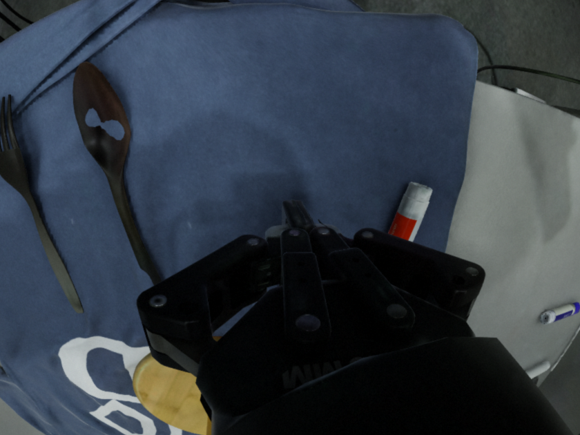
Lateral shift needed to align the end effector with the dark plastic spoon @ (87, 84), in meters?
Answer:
It's 0.12 m left.
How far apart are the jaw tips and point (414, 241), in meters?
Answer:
0.10 m, roughly.
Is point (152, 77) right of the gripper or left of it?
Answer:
Hmm, left.
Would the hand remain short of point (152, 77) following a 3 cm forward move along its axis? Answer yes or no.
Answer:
no
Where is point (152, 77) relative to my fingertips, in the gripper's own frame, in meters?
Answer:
Measured from the fingertips in the gripper's own frame, point (152, 77) lies 0.08 m left, 0.08 m up and 0.02 m forward.
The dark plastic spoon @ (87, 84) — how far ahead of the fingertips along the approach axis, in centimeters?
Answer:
The dark plastic spoon @ (87, 84) is 1 cm ahead.
